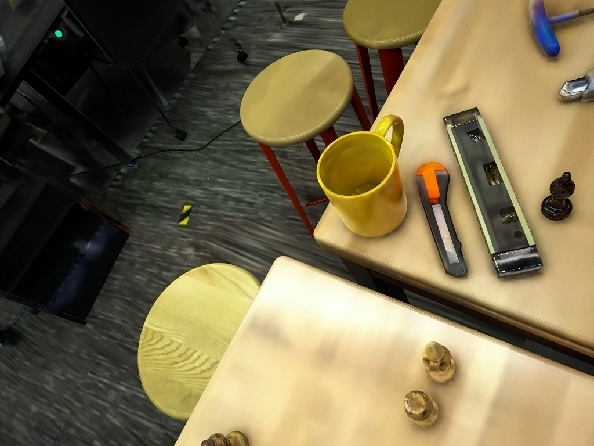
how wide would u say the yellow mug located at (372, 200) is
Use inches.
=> 3.5
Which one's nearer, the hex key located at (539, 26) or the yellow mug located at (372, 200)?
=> yellow mug
